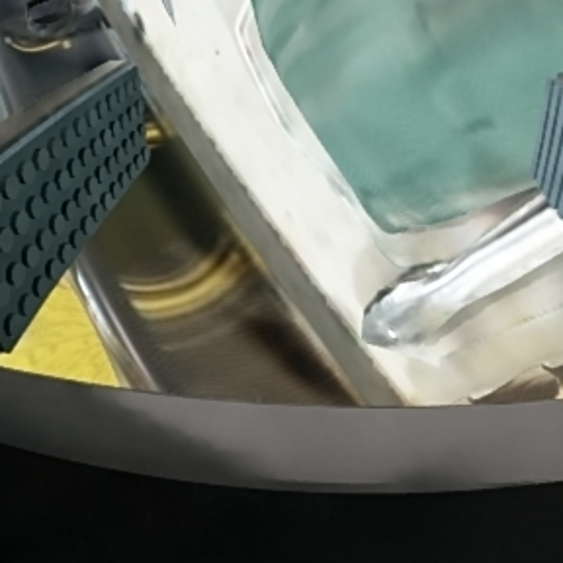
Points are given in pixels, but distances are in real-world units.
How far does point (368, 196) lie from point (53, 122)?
0.163 metres

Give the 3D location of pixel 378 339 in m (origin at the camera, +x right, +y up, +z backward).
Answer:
(0.050, -0.031, -0.262)

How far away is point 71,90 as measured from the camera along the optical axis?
7.6 cm

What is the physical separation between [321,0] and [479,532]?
0.656 ft

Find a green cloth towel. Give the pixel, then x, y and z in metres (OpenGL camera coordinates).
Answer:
[456, 8], at (0.054, 0.084, -0.134)

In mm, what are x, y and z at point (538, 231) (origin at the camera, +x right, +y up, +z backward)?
(86, 15, -154)

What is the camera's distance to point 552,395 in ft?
0.619

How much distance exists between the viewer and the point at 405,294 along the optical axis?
22.4 cm

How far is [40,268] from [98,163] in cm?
2.4

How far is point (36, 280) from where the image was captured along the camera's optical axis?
65 millimetres

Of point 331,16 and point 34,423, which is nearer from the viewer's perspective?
point 34,423

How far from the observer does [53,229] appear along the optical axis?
69 mm

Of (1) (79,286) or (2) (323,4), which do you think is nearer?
(2) (323,4)

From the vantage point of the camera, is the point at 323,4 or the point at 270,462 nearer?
the point at 270,462

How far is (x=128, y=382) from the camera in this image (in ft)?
0.977

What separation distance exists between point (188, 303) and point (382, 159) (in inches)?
6.05

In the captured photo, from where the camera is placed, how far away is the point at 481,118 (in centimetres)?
15.5

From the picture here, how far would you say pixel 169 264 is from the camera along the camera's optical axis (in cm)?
30.2
